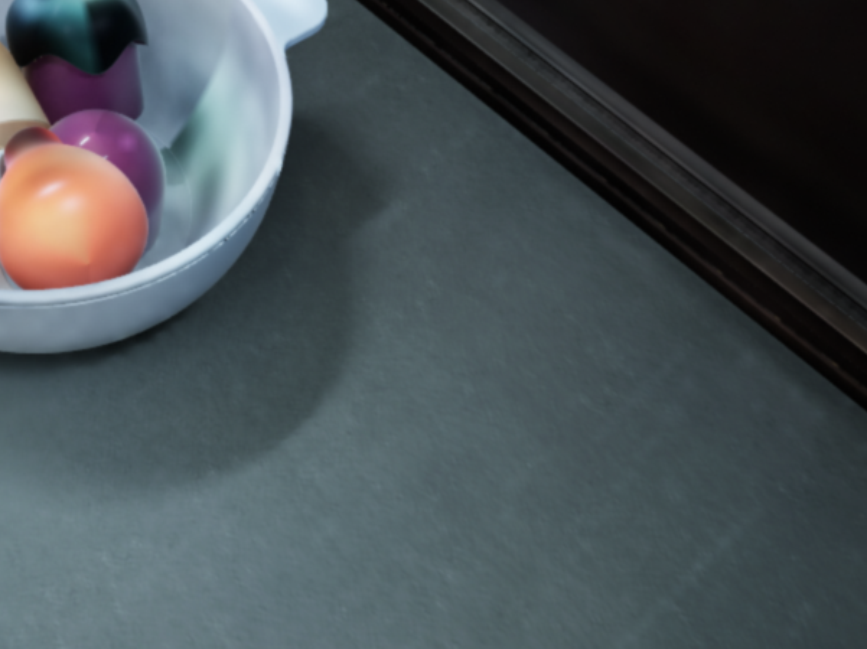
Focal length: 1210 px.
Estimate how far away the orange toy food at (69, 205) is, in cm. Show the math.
True size: about 3.1 cm
Endpoints: (69, 146), (69, 287)
Apparent size = 287 - 146 = 141 px
Distance from the camera = focal length * true size / apparent size = 1210 * 3.1 / 141 = 26.6 cm
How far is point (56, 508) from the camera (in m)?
0.291
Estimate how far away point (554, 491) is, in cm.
30.9
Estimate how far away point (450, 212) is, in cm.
35.2
